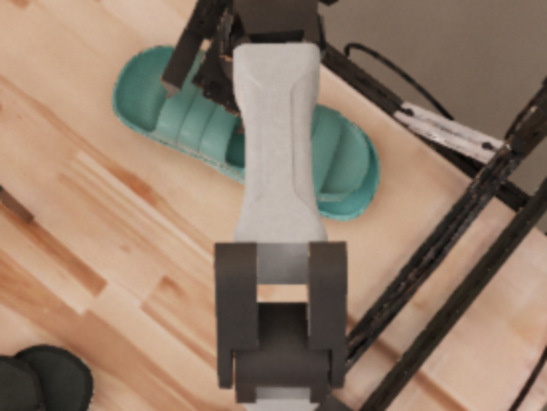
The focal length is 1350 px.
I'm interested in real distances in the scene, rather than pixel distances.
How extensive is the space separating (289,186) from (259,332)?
10.5cm

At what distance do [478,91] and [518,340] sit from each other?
3.090 ft

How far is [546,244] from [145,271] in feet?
1.319

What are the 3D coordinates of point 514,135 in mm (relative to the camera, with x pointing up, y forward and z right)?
(56, 1096, 191)

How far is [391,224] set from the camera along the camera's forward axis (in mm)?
1379

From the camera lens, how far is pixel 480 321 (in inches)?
53.69

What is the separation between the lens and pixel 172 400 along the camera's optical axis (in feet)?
4.428

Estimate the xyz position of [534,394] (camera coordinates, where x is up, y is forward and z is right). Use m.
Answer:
(-0.184, 1.353, 0.254)

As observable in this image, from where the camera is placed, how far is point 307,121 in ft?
3.236

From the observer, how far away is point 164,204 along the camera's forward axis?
4.530 feet

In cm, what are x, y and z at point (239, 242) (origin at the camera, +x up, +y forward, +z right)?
(-2.5, 92.1, -2.3)

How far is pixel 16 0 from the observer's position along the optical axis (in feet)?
4.640

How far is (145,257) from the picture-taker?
1.372m

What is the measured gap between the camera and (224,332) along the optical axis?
93.4 centimetres

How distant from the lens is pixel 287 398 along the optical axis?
996 mm
